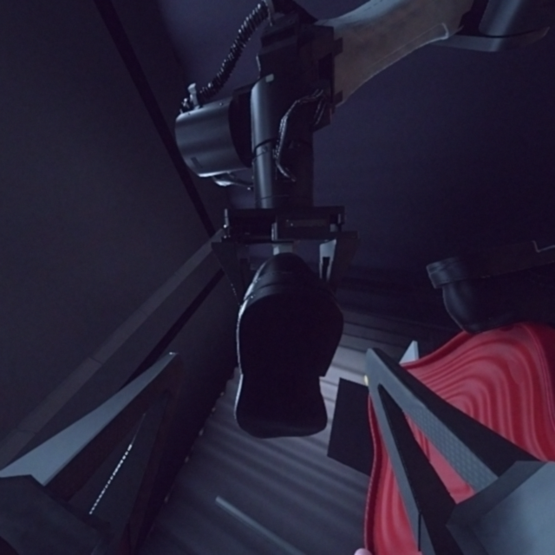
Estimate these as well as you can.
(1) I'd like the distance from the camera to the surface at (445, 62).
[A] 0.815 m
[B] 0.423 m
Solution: A
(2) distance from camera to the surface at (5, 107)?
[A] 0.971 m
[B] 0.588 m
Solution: A
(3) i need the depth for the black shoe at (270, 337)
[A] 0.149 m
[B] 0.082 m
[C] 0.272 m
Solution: A
